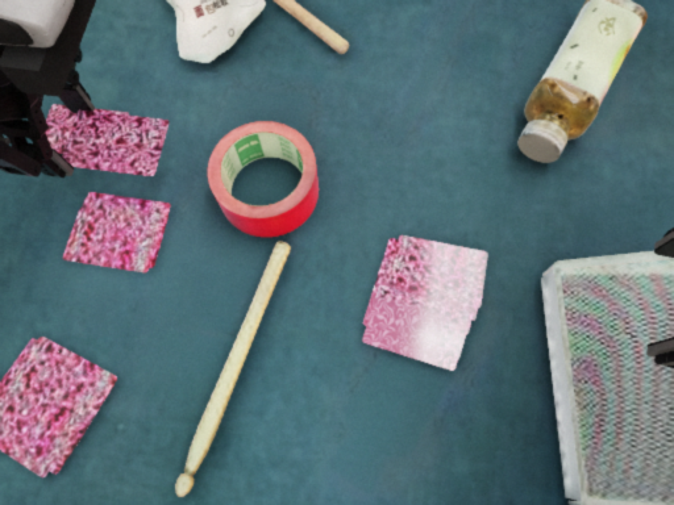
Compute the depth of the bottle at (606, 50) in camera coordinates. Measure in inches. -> 20.5in.
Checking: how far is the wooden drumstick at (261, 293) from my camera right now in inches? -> Estimated at 19.5in.
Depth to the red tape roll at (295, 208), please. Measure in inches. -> The red tape roll at (295, 208) sits about 19.4in away.
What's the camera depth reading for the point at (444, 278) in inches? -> That's 20.1in.
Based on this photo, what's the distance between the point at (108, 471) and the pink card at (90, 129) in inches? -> Straight line: 11.8in.
